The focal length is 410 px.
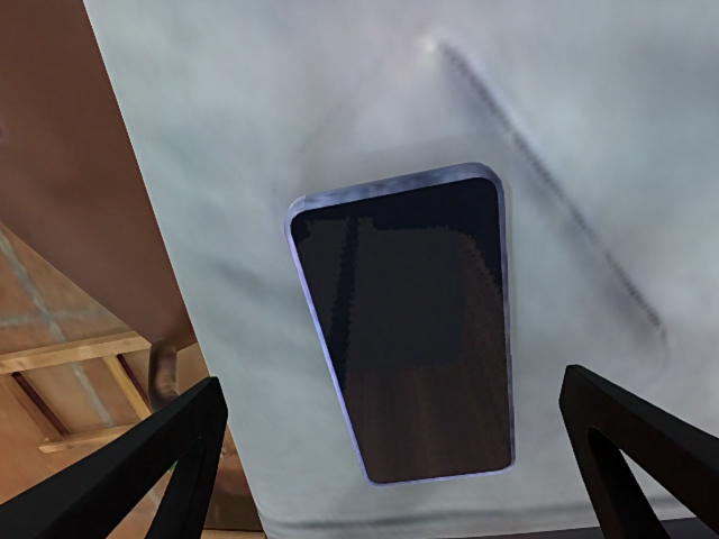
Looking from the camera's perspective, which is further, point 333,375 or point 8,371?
point 8,371

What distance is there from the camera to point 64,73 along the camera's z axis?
0.229 metres

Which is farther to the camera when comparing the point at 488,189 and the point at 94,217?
the point at 94,217

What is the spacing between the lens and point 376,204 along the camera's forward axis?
0.140 meters

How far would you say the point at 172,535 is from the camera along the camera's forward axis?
0.088 m

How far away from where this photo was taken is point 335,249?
14.9 centimetres

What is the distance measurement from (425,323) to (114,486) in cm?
11.8

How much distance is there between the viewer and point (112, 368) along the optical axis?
0.778m

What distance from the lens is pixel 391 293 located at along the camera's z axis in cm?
15.7

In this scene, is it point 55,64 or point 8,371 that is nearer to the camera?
point 55,64

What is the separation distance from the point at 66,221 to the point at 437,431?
26.6cm

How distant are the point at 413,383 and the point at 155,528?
11.3 cm

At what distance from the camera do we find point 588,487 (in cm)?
9.5

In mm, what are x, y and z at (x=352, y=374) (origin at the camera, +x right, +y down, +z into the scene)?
(-3, 45, 178)

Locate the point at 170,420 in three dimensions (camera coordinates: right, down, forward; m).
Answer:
(-0.038, 0.031, 0.084)

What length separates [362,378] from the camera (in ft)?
0.587

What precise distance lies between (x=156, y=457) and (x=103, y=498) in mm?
14
